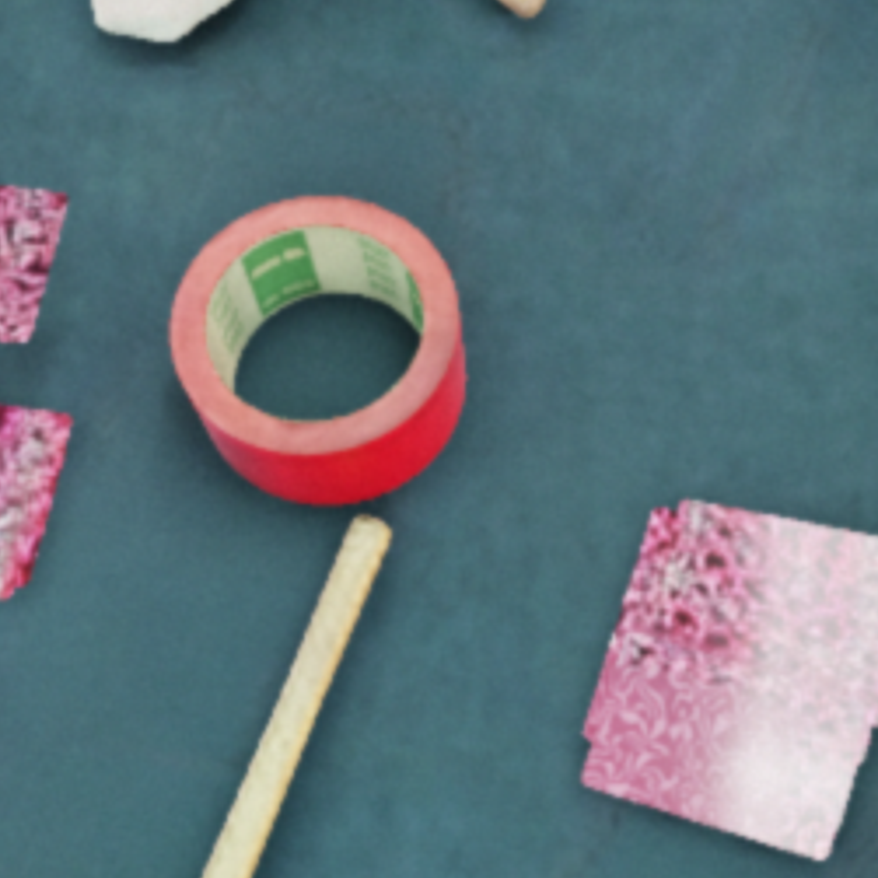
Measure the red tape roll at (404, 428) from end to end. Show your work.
Actual size ≈ 10.9 cm
Endpoints: (318, 195), (318, 502)
Size in pixels = 502 - 195 = 307 px
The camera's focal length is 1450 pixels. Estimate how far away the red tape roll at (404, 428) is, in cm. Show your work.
Depth = focal length * actual size / size in pixels = 1450 * 10.9 / 307 = 51.5 cm
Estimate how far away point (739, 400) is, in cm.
54.2
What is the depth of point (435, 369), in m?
0.49
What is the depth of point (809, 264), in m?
0.56
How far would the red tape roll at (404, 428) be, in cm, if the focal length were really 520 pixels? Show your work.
Depth = focal length * actual size / size in pixels = 520 * 10.9 / 307 = 18.5 cm
